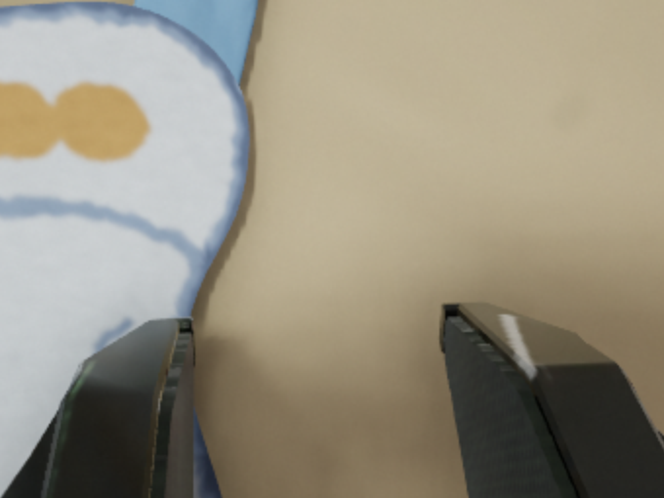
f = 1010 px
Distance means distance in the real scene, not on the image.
- Say how far point <516, 469> is from point <122, 147>.
- 6.1 centimeters
- Which is nearest the camera out of point <155, 450> and point <90, 43>?
- point <155, 450>
- Find the distance between point <502, 426> and the camera.
- 8.3 centimeters
- does point <122, 147> exceed 19 centimeters in distance from the camera
True or false?
- false
- depth of point <516, 469>
- 8.0 centimeters
- From the camera, how far is point <178, 102>?
- 12.1 centimeters
